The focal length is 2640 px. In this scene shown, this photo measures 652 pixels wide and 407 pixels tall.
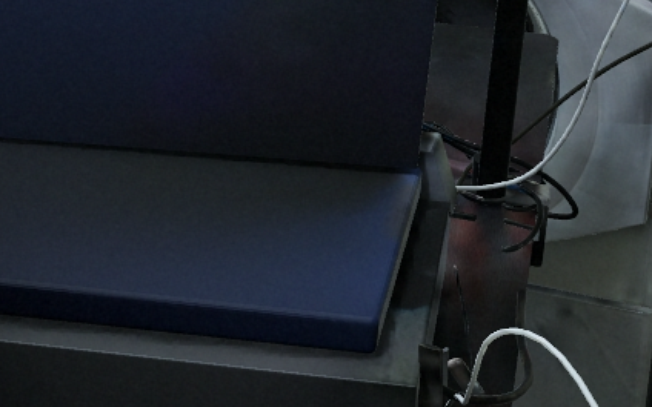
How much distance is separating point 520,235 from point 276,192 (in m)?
0.33

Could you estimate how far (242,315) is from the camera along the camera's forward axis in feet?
6.65

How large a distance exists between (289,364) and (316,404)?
3.6cm

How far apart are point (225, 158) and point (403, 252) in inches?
7.11

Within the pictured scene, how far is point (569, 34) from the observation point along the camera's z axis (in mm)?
3056

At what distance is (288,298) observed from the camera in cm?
203.9

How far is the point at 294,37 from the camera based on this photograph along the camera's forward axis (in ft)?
7.34

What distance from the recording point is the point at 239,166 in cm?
223.6

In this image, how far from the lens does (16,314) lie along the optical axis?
2048mm

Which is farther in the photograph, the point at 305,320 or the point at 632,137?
the point at 632,137

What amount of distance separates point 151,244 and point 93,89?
0.20 meters

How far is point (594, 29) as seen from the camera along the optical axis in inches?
119.74

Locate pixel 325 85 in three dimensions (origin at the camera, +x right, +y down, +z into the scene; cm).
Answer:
(-0.1, -10.1, 223.8)

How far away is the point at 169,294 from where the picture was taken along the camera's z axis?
6.675 ft

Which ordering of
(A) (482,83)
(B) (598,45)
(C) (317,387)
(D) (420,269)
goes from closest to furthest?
(C) (317,387) < (D) (420,269) < (A) (482,83) < (B) (598,45)

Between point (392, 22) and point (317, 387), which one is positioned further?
point (392, 22)

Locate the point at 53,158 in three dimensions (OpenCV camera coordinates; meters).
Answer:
(-0.231, -0.038, 2.229)
